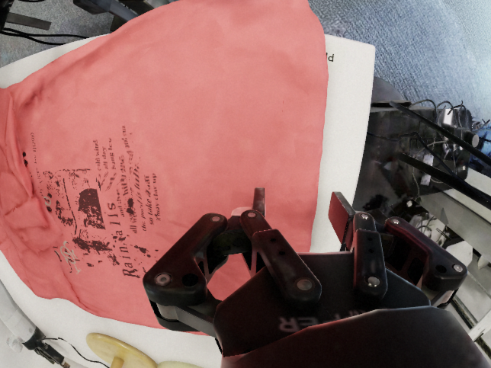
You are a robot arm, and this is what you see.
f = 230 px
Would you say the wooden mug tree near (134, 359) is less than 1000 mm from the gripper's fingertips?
Yes.
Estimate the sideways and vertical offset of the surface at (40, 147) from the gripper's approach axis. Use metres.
To center the surface at (40, 147) on the tool axis, the gripper moves 0.272 m to the left and 0.045 m up.
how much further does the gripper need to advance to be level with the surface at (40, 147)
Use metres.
0.020 m or so.
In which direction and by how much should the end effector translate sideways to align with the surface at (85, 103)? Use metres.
It's 0.189 m to the left.
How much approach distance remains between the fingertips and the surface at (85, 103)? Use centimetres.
About 2.3 cm.
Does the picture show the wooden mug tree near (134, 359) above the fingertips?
No.
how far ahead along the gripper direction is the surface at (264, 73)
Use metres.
Around 0.031 m forward.
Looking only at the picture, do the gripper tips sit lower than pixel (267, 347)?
No.
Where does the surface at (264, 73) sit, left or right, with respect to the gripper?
Left, judging by the image.
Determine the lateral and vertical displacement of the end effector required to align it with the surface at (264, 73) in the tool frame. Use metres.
It's 0.024 m to the left and 0.093 m up in the gripper's frame.
